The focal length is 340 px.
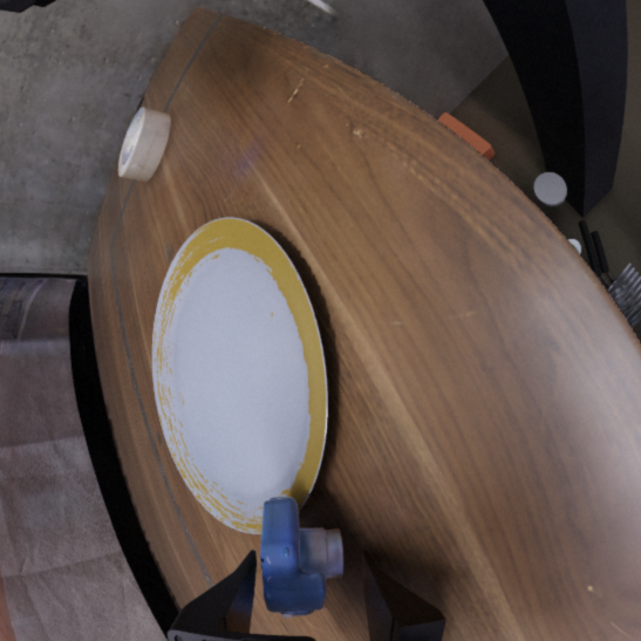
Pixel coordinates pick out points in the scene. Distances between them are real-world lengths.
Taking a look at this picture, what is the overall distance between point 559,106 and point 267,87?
46.3cm

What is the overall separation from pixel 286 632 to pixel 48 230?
3.188 feet

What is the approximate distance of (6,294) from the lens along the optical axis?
547 millimetres

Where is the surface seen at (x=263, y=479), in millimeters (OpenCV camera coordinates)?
(-43, 121, 232)

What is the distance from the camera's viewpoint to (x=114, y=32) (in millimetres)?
389

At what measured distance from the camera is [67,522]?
0.381 m

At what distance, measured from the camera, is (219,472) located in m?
0.275

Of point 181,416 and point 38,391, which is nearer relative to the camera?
point 181,416

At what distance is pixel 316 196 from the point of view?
204mm

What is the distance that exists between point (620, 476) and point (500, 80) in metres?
1.262

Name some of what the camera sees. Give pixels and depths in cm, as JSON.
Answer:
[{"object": "plate", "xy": [247, 455], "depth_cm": 24.5}]

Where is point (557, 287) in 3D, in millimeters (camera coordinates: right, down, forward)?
(97, -15, 114)

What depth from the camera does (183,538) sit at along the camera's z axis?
35.5 centimetres

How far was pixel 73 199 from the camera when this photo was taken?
640mm

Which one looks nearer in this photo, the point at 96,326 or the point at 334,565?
the point at 334,565

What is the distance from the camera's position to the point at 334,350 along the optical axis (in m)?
0.192

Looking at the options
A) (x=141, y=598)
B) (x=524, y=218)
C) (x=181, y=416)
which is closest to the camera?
(x=524, y=218)

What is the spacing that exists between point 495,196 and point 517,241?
0.078 feet
